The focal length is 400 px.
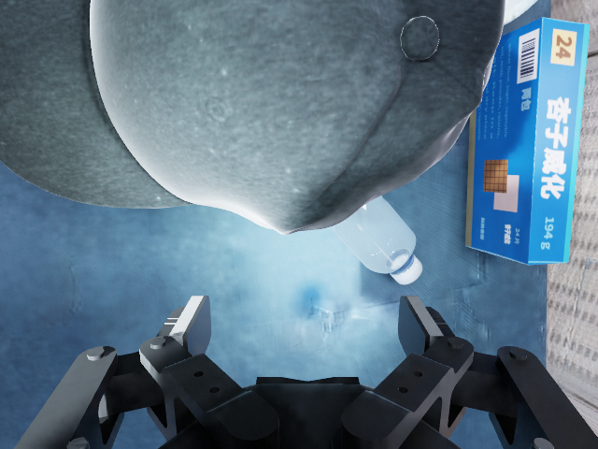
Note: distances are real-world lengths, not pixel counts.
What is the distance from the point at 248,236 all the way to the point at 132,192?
18.4 centimetres

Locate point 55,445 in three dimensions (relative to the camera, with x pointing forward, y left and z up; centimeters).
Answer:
(9.6, 5.8, -5.2)

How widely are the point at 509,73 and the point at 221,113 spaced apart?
1.108 ft

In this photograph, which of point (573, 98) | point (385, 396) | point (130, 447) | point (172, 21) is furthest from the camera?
point (130, 447)

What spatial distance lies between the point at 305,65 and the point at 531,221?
1.021 ft

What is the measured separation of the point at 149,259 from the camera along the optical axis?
0.394m

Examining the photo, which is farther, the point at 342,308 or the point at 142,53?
the point at 342,308

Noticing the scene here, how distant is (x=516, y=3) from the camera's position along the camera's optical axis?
0.342 m

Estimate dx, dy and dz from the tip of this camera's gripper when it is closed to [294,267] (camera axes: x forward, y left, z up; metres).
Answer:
(0.237, 0.007, -0.006)

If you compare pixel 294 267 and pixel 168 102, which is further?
pixel 294 267

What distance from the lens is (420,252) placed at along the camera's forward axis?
0.454m

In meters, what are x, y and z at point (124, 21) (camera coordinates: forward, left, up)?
(0.163, 0.070, 0.082)

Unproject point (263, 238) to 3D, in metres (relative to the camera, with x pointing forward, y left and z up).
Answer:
(0.415, 0.037, -0.015)

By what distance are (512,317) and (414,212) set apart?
188 mm

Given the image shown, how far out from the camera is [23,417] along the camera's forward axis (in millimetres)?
389

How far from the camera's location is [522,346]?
1.643ft

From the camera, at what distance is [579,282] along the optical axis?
0.561 m

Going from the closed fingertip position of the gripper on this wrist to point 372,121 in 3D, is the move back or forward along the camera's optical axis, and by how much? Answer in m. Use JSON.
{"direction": "back", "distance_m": 0.035}

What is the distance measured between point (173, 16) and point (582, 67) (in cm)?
36.8

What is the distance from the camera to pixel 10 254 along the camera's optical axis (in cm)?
36.8

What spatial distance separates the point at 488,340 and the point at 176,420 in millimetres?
463

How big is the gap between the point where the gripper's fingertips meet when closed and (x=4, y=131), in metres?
0.186

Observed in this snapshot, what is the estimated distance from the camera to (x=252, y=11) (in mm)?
135

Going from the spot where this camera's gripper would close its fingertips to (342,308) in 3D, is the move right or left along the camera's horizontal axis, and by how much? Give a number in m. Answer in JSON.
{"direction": "right", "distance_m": 0.045}

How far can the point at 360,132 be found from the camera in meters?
0.154

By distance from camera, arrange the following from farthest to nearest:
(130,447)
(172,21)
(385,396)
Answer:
(130,447) → (172,21) → (385,396)
